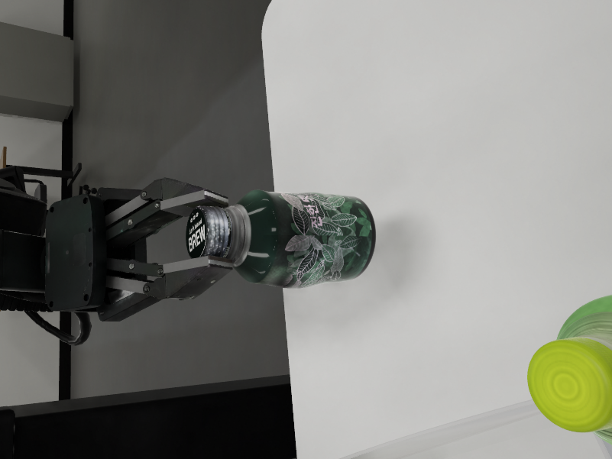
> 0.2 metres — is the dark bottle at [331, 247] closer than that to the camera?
no
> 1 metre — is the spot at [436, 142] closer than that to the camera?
yes
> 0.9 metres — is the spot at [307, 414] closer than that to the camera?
yes
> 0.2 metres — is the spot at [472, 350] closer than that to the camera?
no
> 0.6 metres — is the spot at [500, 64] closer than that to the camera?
yes
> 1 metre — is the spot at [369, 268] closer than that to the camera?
yes
